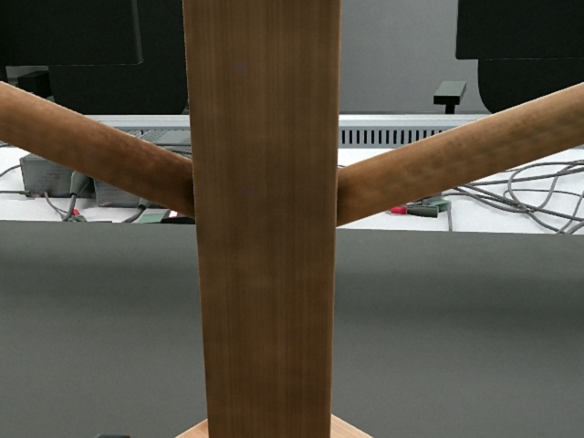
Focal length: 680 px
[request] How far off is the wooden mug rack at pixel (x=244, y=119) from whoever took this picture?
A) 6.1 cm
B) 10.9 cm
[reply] B)
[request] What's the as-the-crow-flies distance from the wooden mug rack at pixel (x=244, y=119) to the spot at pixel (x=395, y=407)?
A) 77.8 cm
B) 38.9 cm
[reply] B)
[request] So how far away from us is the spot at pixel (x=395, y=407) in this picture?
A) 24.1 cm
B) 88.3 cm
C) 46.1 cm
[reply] C)
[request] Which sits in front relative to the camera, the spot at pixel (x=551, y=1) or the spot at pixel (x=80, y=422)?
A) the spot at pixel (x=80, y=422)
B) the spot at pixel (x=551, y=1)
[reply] A)
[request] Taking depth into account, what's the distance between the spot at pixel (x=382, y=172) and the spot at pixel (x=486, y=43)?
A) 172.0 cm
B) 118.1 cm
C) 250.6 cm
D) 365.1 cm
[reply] B)
